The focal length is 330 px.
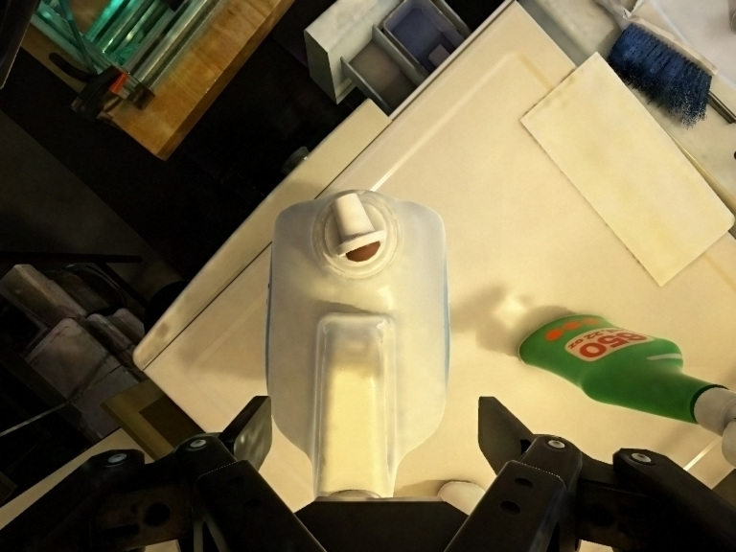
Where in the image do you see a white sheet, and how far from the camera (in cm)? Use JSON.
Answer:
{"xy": [658, 210], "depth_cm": 43.2}

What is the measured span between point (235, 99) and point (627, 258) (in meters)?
1.526

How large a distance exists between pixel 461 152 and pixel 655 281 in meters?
0.307

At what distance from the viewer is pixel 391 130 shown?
0.428 meters

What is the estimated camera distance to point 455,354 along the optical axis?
17.51 inches

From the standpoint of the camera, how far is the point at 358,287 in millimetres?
238

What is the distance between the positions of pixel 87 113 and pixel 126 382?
69.7cm

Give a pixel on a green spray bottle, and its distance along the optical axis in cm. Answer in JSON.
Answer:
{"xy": [642, 366], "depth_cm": 29.5}

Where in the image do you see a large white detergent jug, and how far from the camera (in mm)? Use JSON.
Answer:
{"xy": [336, 408], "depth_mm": 183}

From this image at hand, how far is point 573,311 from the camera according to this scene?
0.443 meters

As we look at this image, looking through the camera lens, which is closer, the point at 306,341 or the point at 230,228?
the point at 306,341

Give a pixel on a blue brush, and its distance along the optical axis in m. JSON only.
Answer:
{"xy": [663, 55], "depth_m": 0.478}

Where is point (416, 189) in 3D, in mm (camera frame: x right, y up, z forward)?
(63, 112, 434)

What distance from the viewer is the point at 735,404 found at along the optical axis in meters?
0.226

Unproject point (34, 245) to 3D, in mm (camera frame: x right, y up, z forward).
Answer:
(-1454, 131, 1456)

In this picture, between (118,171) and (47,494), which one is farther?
(118,171)

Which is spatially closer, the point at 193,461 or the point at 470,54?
the point at 193,461

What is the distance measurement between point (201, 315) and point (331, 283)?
0.279 meters

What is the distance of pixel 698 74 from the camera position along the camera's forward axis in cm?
47.7

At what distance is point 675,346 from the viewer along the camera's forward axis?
12.75 inches

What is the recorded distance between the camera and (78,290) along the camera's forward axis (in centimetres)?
108.0
